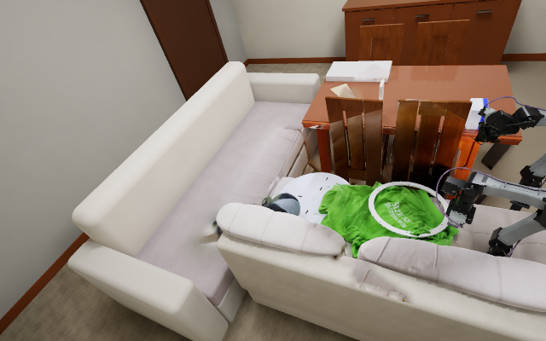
distance from camera to the white flat box seen at (368, 74)? Answer in metres. 2.17m
camera to the dining chair seen at (350, 141) distance pls
Answer in metres. 1.94m
Could you tell me how far apart the circular frame ring seen at (374, 214) and the cushion seen at (430, 259) really are? Answer in metres. 0.50m
depth of the cushion seen at (430, 259)
Answer in metres. 1.03m
Roughly how far is the spot at pixel (419, 57) from the dining chair seen at (350, 141) in the actual scene? Answer in metres. 1.02m
Taking the spot at pixel (531, 189) as the closer one, how much farther is the spot at pixel (451, 184)? Answer in metres. 0.18m
Tell me how far into the scene the spot at pixel (398, 131) sits, measured from the camera. Answer in metres. 1.73m
Who's farther from the camera here, the spot at pixel (415, 57) or the circular frame ring seen at (374, 214)? the spot at pixel (415, 57)
